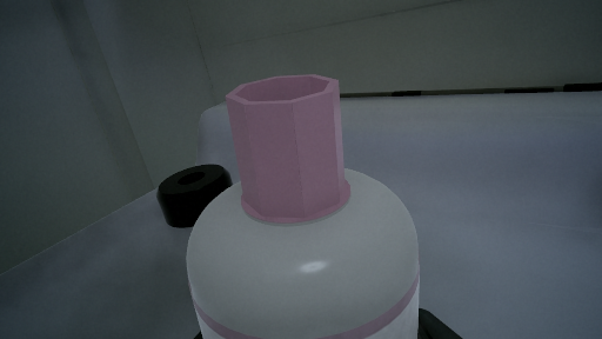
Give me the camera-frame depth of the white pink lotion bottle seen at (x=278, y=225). 6.7 cm.
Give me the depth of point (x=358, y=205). 7.1 cm.
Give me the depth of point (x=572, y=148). 18.9 cm.
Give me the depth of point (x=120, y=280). 23.0 cm.
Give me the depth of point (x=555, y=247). 18.1 cm.
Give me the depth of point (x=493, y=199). 20.9 cm.
